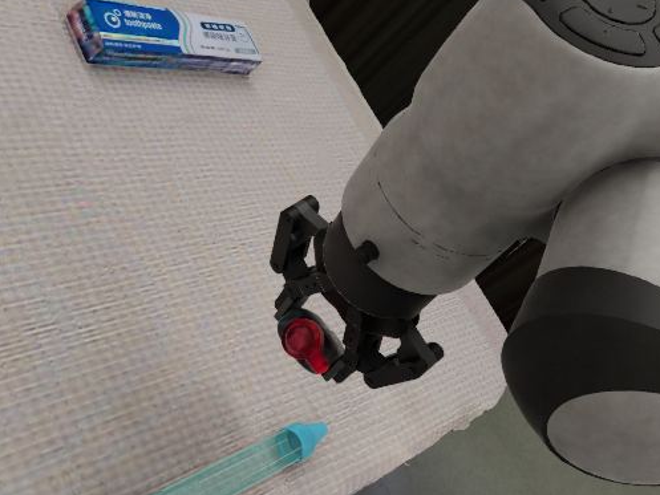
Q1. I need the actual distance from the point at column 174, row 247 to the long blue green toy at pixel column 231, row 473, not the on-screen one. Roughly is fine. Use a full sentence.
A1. The point at column 174, row 247 and the long blue green toy at pixel column 231, row 473 sit about 23 centimeters from each other.

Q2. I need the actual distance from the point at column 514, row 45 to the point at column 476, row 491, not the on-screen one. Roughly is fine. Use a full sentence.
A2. The point at column 514, row 45 and the point at column 476, row 491 sit about 185 centimeters from each other.

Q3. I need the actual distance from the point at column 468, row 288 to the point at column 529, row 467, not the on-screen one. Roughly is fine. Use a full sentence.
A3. The point at column 468, row 288 and the point at column 529, row 467 sit about 132 centimeters from each other.

